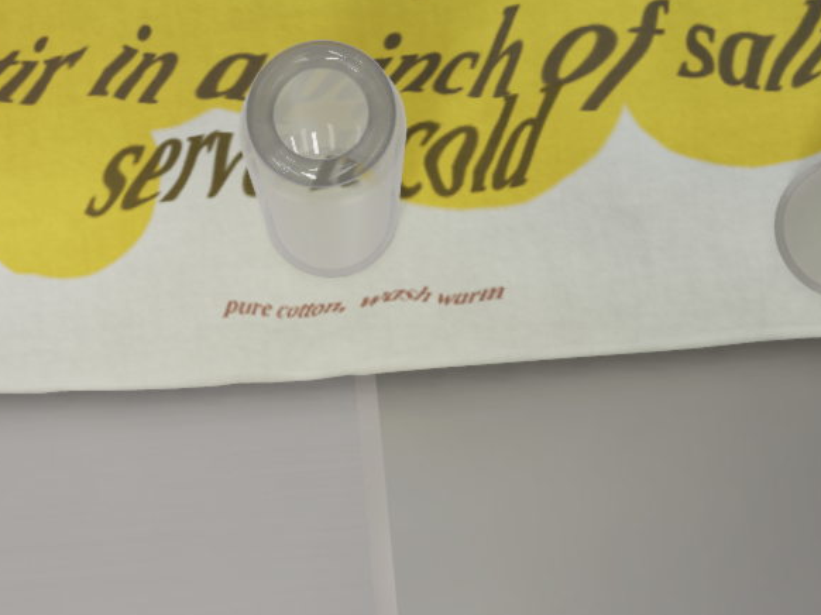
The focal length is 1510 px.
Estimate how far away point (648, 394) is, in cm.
46.0
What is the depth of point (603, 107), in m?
0.460
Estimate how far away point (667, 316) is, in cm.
45.1
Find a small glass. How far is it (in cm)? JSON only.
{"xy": [299, 117], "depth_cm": 34.9}
